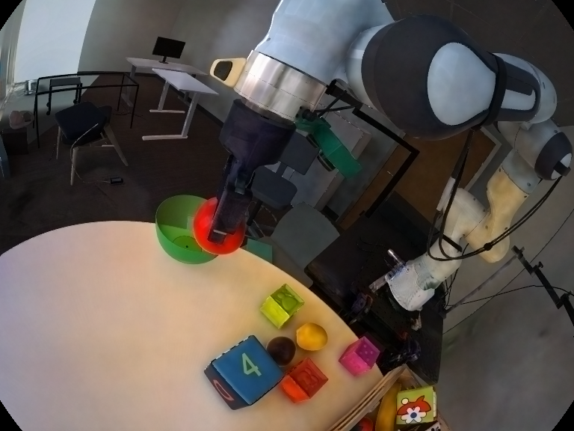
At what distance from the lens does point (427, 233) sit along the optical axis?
1192 mm

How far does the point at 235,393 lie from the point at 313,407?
0.18 m

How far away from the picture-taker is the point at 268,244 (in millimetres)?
1569

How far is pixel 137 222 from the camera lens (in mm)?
443

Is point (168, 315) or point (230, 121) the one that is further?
point (168, 315)

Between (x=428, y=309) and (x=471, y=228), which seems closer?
(x=471, y=228)

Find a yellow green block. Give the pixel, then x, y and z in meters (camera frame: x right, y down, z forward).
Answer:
[284, 301], at (-0.005, 0.159, 0.418)

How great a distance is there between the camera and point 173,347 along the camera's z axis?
0.30 meters

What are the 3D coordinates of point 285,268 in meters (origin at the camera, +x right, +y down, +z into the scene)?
(-0.012, 0.335, 1.470)

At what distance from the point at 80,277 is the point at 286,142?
16.04 inches

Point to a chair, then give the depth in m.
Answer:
[77,123], 1.239 m

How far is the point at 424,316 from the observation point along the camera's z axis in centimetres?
73.1

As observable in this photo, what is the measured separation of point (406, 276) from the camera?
65.3 cm

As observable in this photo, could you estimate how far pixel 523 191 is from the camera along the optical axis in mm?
344

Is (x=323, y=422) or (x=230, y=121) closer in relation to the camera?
(x=230, y=121)

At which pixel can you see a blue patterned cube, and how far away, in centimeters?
(242, 385), 24.0 centimeters

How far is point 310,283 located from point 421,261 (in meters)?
0.93

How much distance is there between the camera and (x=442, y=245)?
0.57m

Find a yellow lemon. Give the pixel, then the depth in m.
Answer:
(309, 338), 0.387 m

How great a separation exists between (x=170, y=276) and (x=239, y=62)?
376mm

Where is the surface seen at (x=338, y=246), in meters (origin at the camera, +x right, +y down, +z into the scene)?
(0.178, 0.108, 0.802)

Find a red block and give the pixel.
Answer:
(295, 388)
